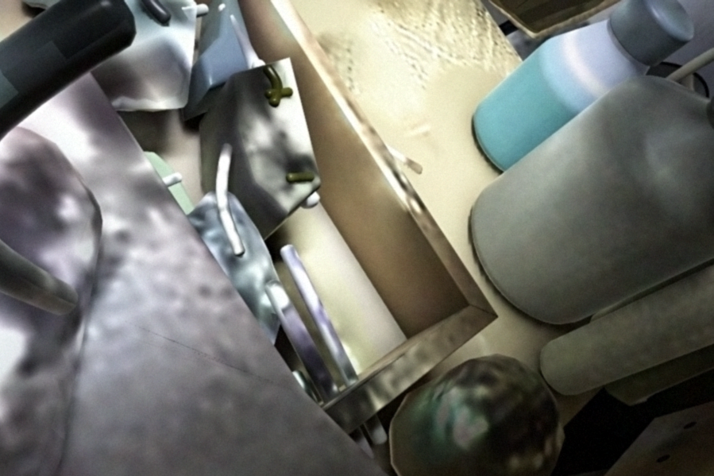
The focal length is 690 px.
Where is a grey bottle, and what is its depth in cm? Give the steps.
Position in the image: (600, 199)
Endpoints: (570, 120), (648, 288)
Size in the image = sqrt((648 - 570)^2 + (288 - 120)^2) = 185 px
Physical size: about 5.9 cm
Distance = focal length * physical size / size in the image = 690 * 5.9 / 185 = 22.0 cm
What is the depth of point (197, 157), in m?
0.201
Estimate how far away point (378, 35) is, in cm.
28.1
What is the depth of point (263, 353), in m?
0.127
